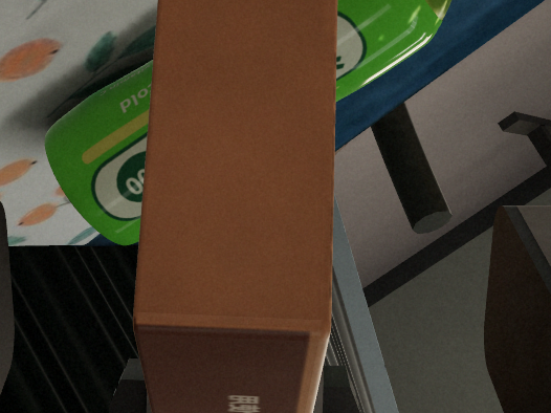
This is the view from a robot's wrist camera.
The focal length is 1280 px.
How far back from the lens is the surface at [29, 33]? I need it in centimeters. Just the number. 48
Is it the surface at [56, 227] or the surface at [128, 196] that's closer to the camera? surface at [128, 196]
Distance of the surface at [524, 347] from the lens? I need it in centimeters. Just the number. 14
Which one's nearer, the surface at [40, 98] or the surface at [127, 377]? surface at [127, 377]
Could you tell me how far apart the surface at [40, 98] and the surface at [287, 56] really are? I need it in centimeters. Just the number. 39
